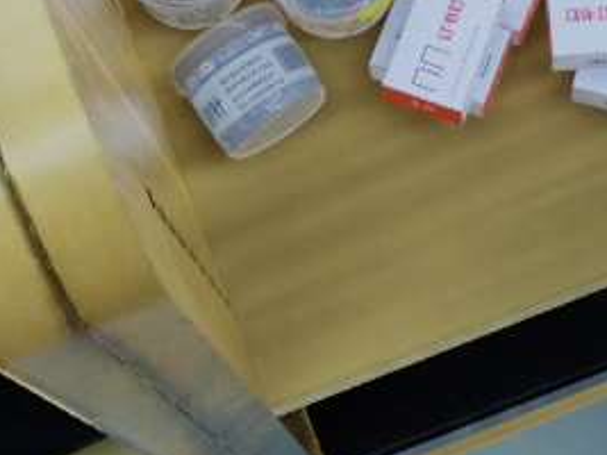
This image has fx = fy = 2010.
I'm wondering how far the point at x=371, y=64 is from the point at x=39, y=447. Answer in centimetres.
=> 26.5 centimetres.
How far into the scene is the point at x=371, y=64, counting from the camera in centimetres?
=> 84.3 centimetres.
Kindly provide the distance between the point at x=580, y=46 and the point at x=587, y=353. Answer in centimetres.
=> 29.4 centimetres.
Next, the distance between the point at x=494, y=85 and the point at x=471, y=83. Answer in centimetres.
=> 3.3 centimetres.
